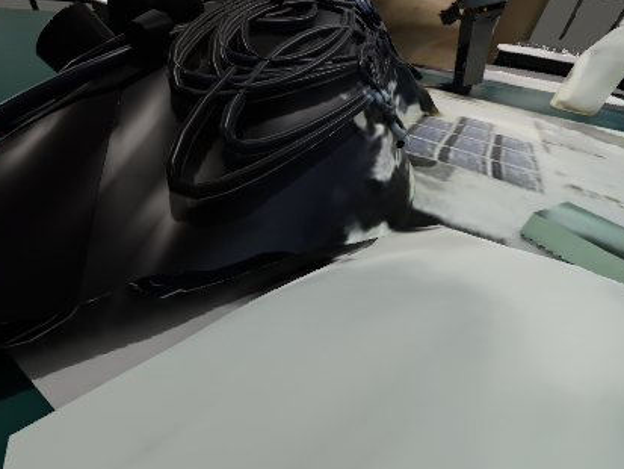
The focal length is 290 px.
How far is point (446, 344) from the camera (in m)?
0.074
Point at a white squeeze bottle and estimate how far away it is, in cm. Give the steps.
Pixel: (593, 85)
Edges: (580, 55), (618, 84)
Size in the image = √((618 − 580)² + (84 − 55)²) = 48 px
Physical size ≈ 7.9 cm
Distance from the camera = focal length × physical size / size in the image = 290 × 7.9 / 48 = 47.7 cm
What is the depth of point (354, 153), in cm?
15.8
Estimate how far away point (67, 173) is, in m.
0.086
